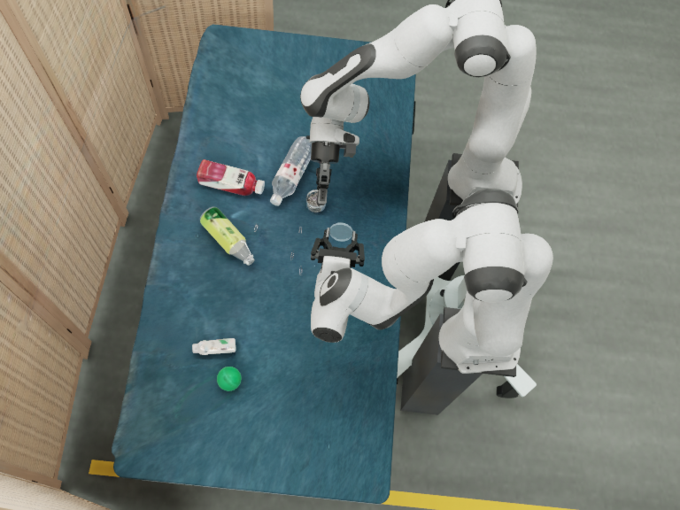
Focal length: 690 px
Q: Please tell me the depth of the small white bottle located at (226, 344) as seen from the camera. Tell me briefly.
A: The distance from the camera to the small white bottle located at (226, 344) is 1.84 m.
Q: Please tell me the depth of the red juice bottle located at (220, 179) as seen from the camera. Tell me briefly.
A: The distance from the camera to the red juice bottle located at (220, 179) is 2.00 m.
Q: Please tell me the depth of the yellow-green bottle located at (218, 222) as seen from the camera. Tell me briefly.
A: The distance from the camera to the yellow-green bottle located at (218, 222) is 1.94 m.
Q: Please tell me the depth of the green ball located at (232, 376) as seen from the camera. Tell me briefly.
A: The distance from the camera to the green ball located at (232, 376) is 1.78 m.
